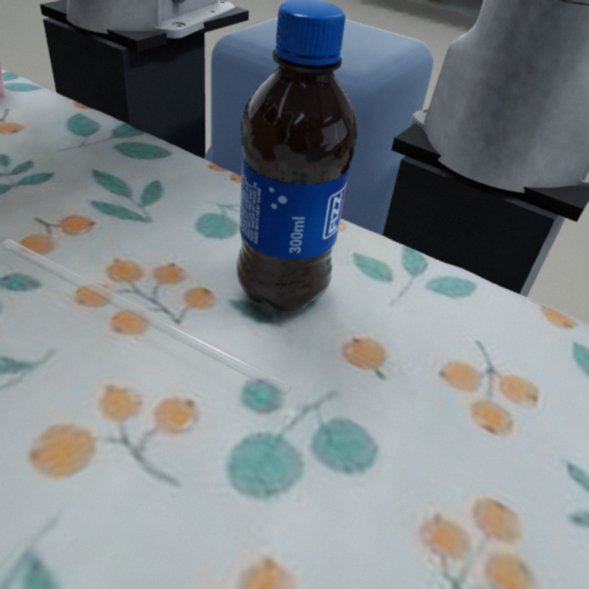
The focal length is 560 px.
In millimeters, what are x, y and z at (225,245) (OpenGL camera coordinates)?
(-47, 33, -381)

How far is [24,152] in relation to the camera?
0.447 metres

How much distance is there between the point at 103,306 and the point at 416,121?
0.356 meters

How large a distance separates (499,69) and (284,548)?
38.1 cm

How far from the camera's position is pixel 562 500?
26.0 cm

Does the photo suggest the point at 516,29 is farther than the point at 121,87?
No

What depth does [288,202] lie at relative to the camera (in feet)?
0.913

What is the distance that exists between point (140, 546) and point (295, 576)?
6.3 cm

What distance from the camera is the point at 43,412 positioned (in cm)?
26.8

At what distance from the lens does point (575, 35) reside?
1.318ft

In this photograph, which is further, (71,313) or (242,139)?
(71,313)

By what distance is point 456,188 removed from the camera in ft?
1.609

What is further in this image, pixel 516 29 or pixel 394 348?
pixel 516 29

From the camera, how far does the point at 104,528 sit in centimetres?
22.9

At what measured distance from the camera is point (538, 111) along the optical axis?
0.436m

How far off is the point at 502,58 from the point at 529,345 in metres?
0.232

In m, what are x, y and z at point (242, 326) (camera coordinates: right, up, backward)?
(-0.030, -0.018, -0.324)
